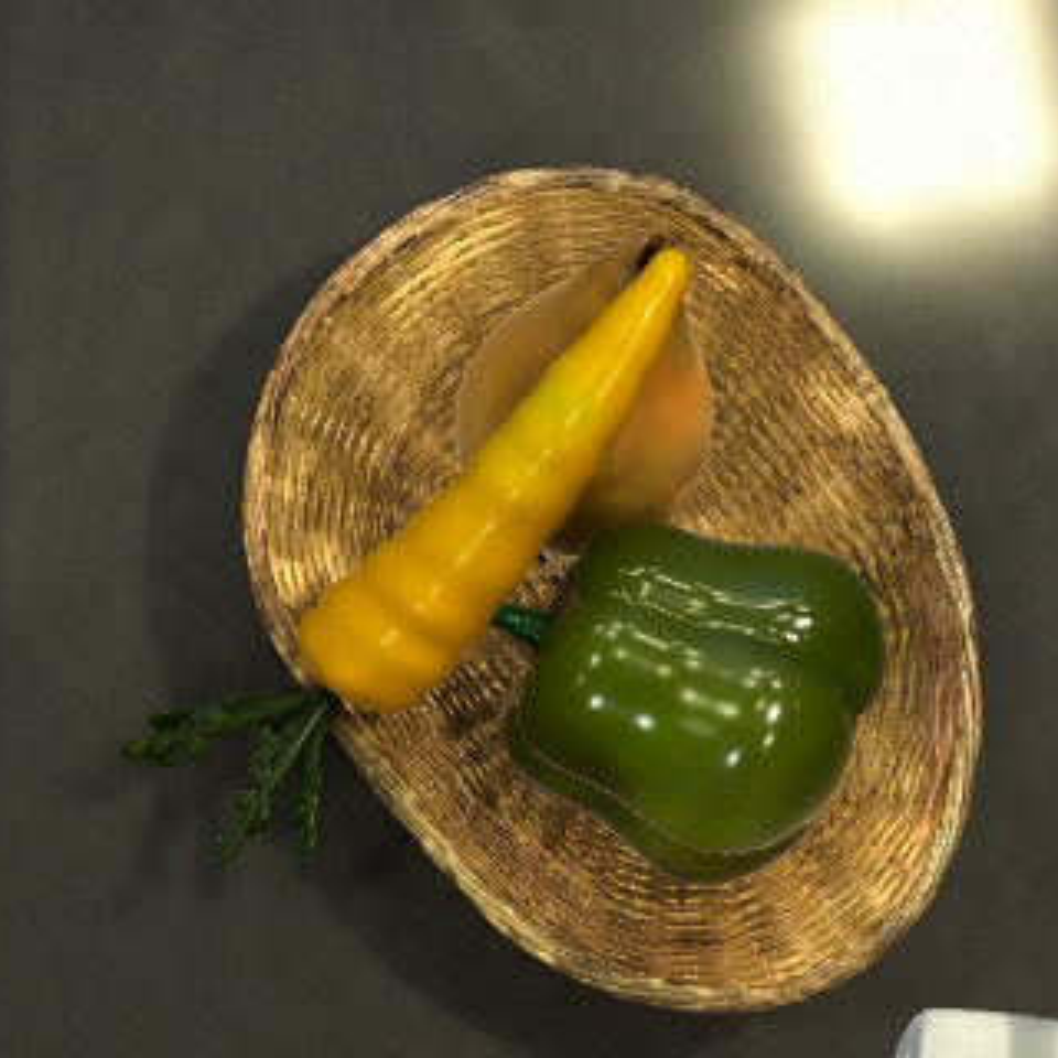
Prompt: How much distance lies between the green bell pepper @ [686, 722] and the yellow-orange carrot @ [481, 520], point to point, in cm? Round it. Don't use digits.
Response: seven centimetres

Prompt: how wide would u say the green bell pepper @ [686, 722] is
Use cm. Round it. Don't use digits.
Response: nine centimetres

Prompt: Along the viewing direction, how far away is the yellow-orange carrot @ [481, 520], in cm? Round it. Don't use digits.
Response: one hundred twenty-one centimetres

Prompt: What's the z-distance of the green bell pepper @ [686, 722] from the camera, in cm? Round it. Don't use digits.
Response: one hundred twenty-two centimetres

